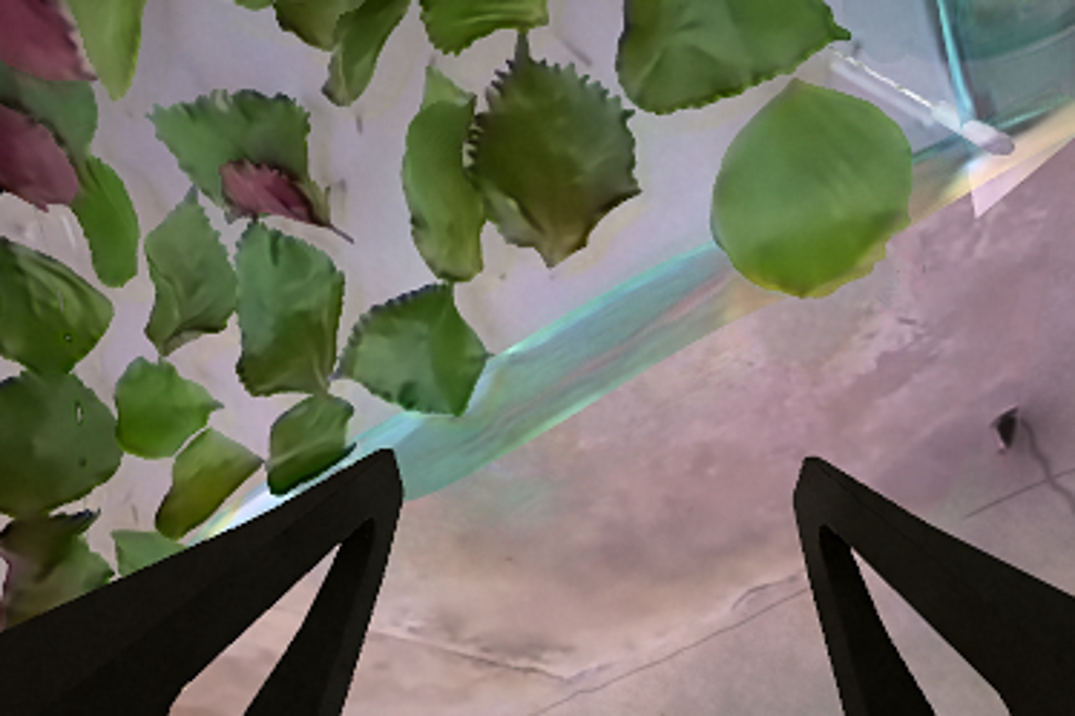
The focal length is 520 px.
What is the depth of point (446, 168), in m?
0.183
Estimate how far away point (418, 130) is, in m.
0.180
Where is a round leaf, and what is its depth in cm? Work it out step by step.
Location: (794, 176)
Endpoints: (736, 135), (885, 247)
Span in the image = sqrt((885 - 736)^2 + (247 - 135)^2) = 186 px
True span ≈ 6.2 cm
Distance = focal length * true span / span in the image = 520 * 6.2 / 186 = 17.3 cm
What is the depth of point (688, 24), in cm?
17.2
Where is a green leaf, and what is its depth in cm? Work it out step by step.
Location: (455, 248)
Endpoints: (433, 66), (448, 281)
Span in the image = sqrt((448 - 433)^2 + (281 - 66)^2) = 216 px
True span ≈ 8.4 cm
Distance = focal length * true span / span in the image = 520 * 8.4 / 216 = 20.2 cm
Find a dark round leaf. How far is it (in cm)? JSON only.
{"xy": [21, 429], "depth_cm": 28.1}
